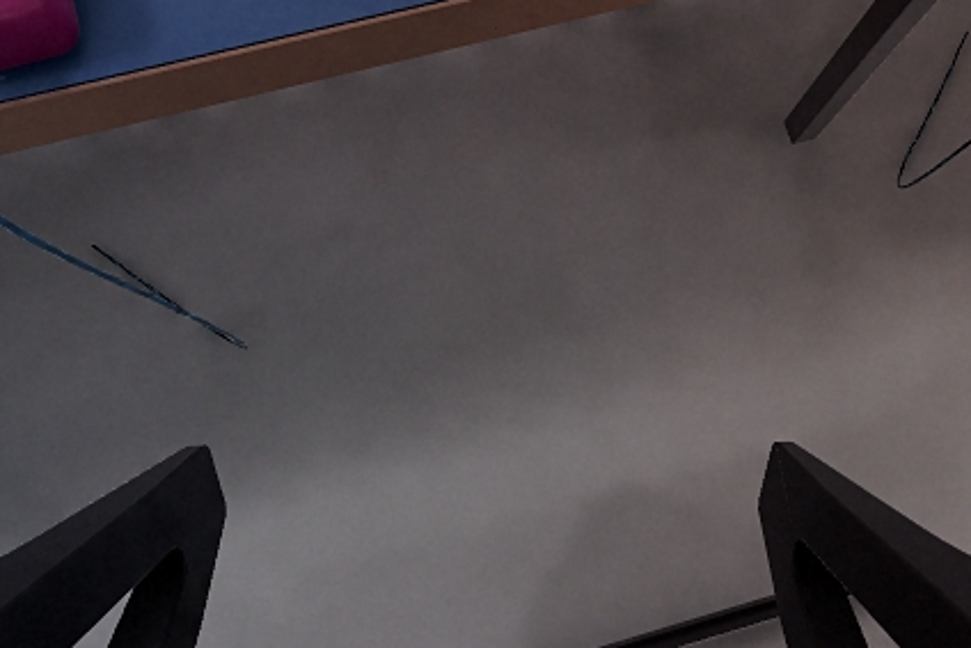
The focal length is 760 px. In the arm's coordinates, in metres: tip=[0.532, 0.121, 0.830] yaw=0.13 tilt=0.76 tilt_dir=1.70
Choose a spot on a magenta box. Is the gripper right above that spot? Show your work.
Magenta box: pixel (1, 10)
Spot straight below the gripper: (515, 474)
Error right in the picture ≈ -0.194 m
Error up in the picture ≈ 0.179 m
Picture right, in the arm's axes = (cos(yaw), sin(yaw)) = (cos(0.13), sin(0.13)) = (0.992, 0.130)
Picture up, in the arm's axes = (-sin(yaw), cos(yaw)) = (-0.130, 0.992)
Move = error right * picture right + error up * picture up = -0.194 * (0.992, 0.130) + 0.179 * (-0.130, 0.992) = (-0.216, 0.152) m
Target = tip + move = (0.532, 0.121) + (-0.216, 0.152) = (0.316, 0.273) m
Length of the move = sqrt((-0.216)^2 + 0.152^2) = 0.264 m
Lined up (within 0.02 m)? 0.264 >= 0.02, so no
